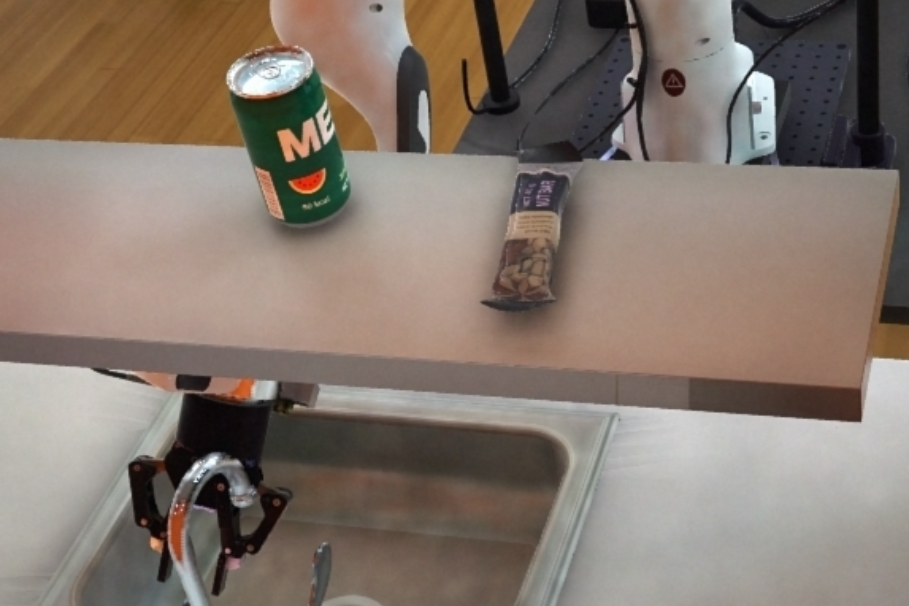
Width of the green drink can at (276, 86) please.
The green drink can at (276, 86) is roughly 5.5 cm across.
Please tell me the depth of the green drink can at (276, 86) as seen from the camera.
The green drink can at (276, 86) sits 104.4 cm from the camera.
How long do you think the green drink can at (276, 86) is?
The longest visible dimension of the green drink can at (276, 86) is 11.5 cm.
